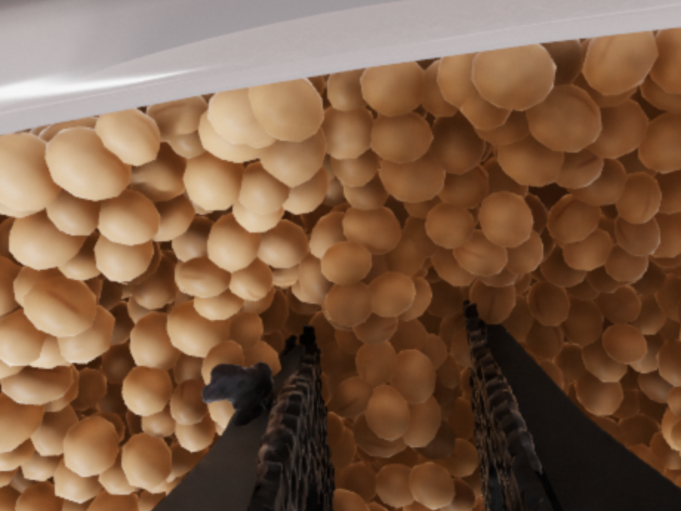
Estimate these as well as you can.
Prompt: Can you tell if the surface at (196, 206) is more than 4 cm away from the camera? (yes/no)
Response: yes

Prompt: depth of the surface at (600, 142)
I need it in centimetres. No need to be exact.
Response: 6

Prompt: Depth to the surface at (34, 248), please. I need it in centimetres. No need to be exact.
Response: 7

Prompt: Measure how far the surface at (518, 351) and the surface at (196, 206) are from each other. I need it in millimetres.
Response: 48

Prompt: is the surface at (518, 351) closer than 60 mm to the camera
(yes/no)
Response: no

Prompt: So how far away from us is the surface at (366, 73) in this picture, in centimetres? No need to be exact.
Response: 6

